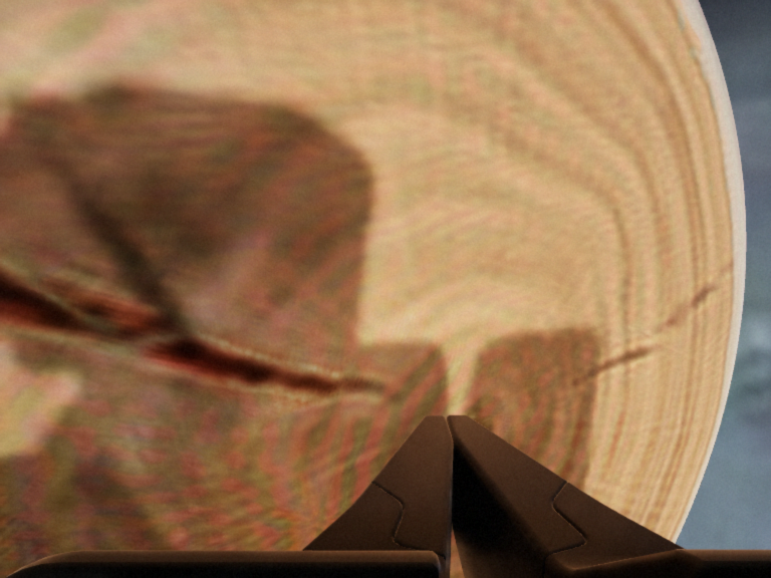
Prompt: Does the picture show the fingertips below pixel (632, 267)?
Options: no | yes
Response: yes

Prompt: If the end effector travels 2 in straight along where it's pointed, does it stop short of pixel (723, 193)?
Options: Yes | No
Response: Yes

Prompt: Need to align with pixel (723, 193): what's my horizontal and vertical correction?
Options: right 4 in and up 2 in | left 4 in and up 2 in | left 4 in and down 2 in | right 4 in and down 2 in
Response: right 4 in and up 2 in

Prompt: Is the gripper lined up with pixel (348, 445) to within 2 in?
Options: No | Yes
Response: Yes

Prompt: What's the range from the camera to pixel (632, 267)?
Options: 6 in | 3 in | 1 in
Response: 6 in

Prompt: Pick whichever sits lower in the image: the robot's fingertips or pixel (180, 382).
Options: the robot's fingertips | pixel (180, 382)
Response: the robot's fingertips

